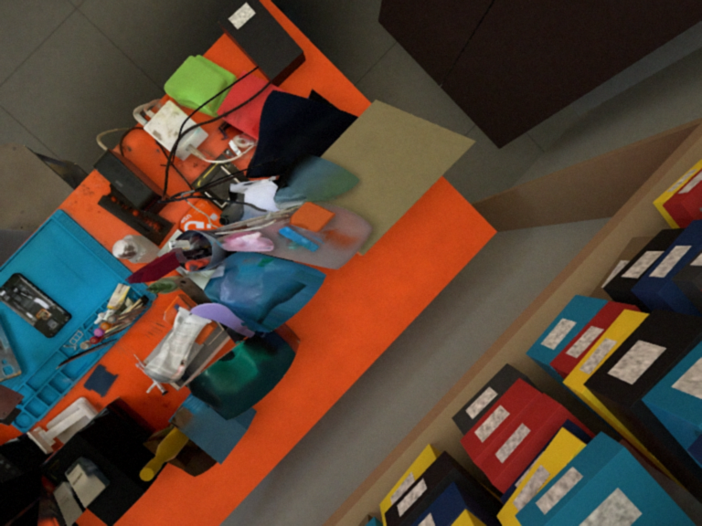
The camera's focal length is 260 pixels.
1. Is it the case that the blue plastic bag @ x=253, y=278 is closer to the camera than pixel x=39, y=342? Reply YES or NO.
YES
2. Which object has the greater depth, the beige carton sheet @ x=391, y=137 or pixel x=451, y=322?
pixel x=451, y=322
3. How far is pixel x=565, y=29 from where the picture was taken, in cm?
79.0
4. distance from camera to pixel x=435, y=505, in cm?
26.4
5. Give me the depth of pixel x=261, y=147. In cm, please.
57.1
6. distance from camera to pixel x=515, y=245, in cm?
91.9
